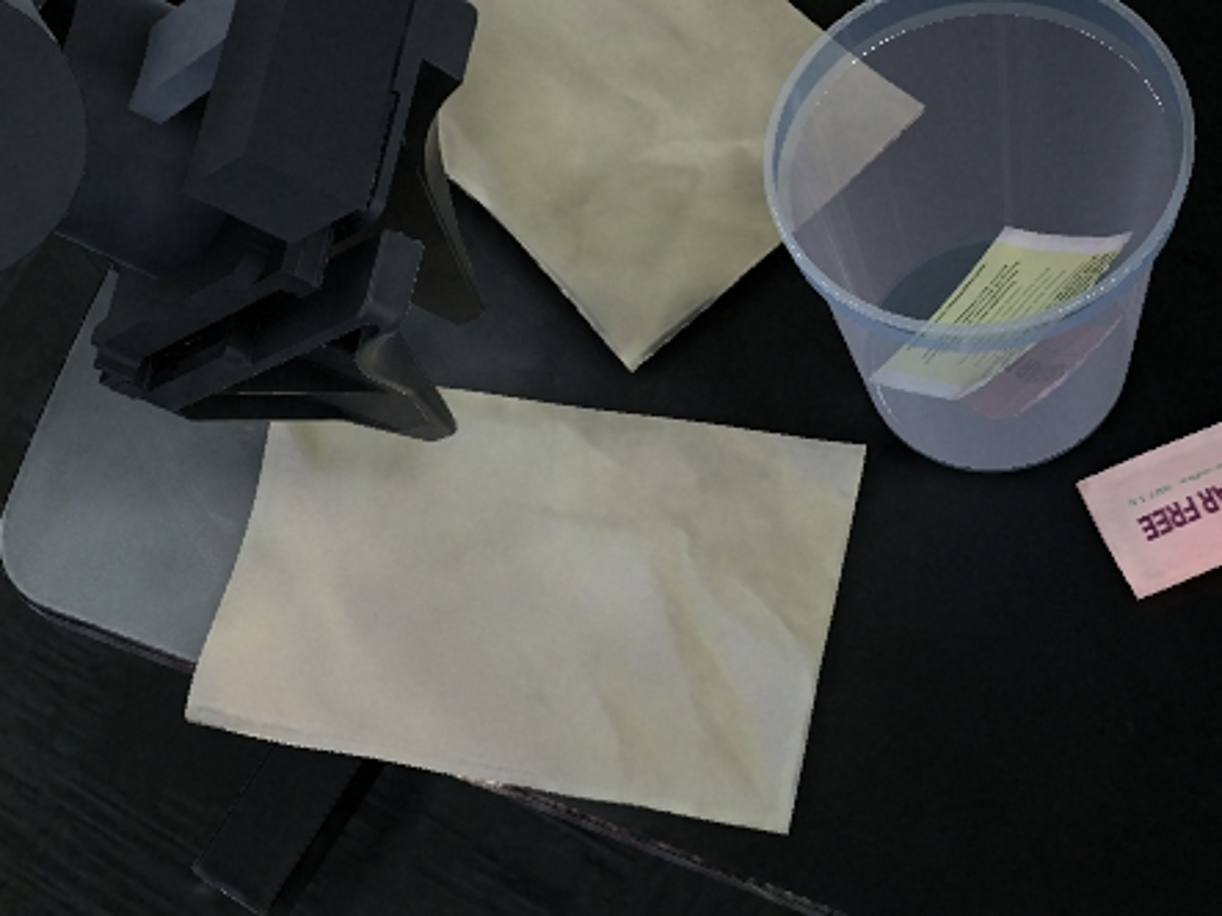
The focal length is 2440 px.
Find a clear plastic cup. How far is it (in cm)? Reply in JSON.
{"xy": [958, 122], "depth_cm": 60.5}
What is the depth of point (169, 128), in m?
0.523
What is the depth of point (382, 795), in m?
1.710
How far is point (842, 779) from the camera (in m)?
0.613
